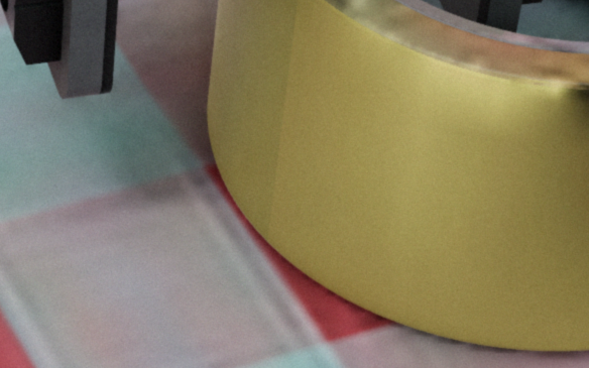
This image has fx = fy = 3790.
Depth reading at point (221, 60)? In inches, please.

22.0

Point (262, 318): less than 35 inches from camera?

Yes

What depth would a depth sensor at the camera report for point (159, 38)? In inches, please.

23.3

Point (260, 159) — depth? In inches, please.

21.7

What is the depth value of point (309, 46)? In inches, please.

20.8

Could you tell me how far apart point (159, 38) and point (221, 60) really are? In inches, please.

1.3

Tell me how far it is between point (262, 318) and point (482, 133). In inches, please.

1.9

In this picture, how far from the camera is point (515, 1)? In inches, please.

21.5

